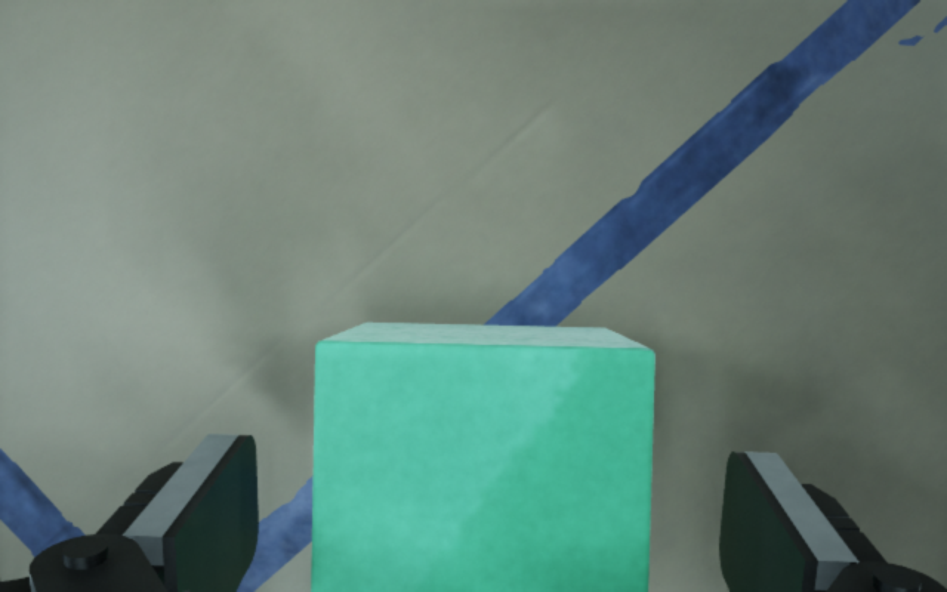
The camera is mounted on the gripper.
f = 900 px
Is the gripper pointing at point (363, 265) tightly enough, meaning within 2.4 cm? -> no
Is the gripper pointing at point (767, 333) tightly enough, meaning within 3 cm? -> no
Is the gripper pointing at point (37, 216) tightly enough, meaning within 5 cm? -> no
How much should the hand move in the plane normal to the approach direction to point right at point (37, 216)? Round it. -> 9 cm left, 4 cm up
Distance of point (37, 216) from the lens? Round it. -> 18 cm
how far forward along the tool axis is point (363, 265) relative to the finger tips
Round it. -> 3 cm
